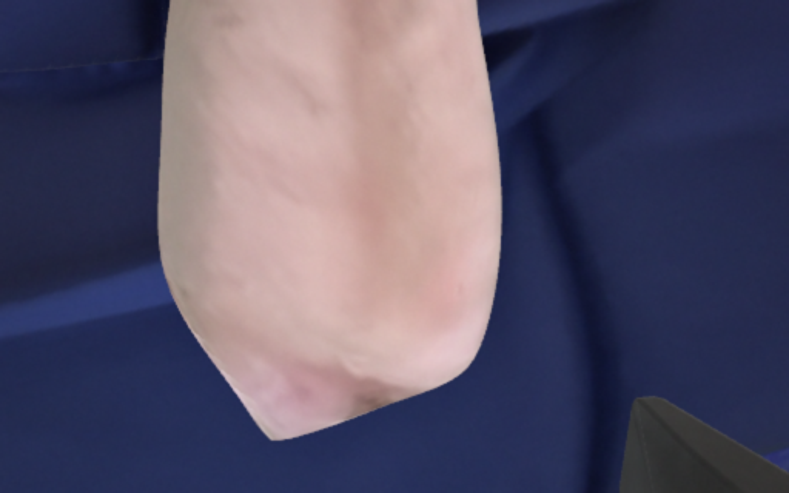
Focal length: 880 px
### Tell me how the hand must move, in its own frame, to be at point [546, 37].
Right 4.3 cm, up 2.2 cm and forward 9.0 cm

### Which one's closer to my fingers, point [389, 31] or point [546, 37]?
Point [389, 31]

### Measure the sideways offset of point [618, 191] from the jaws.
Right 5.5 cm

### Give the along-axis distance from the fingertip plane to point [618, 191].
About 6.9 cm

